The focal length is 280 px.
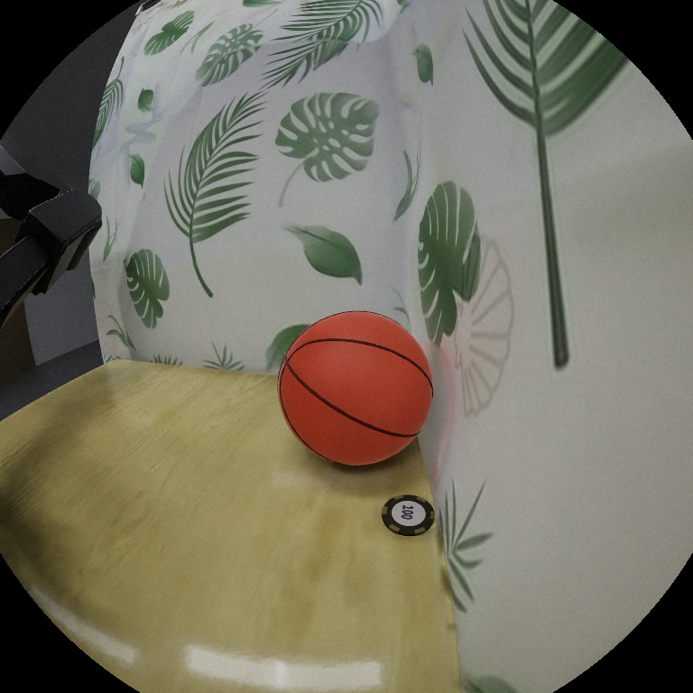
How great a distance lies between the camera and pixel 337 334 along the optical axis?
0.19 m

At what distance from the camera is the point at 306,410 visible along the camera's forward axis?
18.1cm

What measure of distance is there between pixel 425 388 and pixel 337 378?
0.219 ft

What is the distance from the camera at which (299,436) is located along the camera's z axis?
0.20m

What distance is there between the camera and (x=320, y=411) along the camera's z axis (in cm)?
17.6

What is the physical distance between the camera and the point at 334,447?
18.3 centimetres

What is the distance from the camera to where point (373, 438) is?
177mm

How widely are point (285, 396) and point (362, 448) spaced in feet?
0.22

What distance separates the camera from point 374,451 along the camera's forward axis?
18.4cm

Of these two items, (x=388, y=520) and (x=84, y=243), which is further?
(x=84, y=243)

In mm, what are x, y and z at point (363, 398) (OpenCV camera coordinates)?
(10, 32, 171)

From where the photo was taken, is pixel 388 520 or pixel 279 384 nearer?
pixel 388 520

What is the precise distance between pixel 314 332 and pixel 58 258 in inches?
14.14

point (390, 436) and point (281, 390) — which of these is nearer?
point (390, 436)

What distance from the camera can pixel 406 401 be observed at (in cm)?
18.0

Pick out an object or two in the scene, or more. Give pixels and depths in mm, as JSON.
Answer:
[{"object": "orange basketball", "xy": [358, 361], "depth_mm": 177}]

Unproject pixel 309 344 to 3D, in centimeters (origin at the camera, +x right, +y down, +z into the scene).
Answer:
(-2.6, -0.2, 19.4)

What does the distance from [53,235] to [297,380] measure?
1.196 ft
